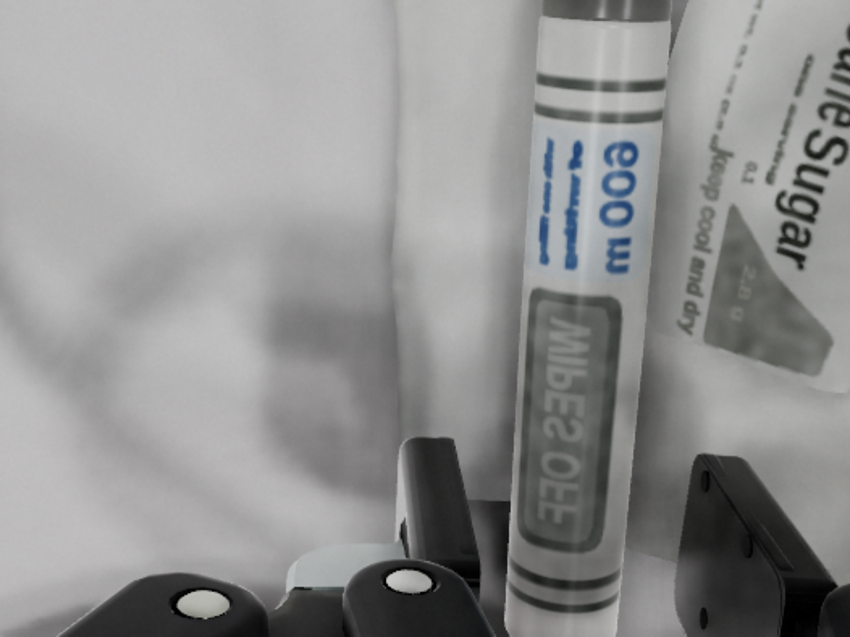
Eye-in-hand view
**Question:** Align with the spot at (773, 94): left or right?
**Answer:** right

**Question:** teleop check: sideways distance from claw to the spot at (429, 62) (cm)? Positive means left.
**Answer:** 1.7

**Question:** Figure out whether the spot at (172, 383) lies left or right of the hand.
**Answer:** left

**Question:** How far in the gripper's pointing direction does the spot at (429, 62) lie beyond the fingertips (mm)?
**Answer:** 12

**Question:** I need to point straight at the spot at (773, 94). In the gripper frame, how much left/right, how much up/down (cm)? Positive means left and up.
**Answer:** [-2.4, 5.3]

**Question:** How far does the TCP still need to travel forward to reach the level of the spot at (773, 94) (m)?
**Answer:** 0.006

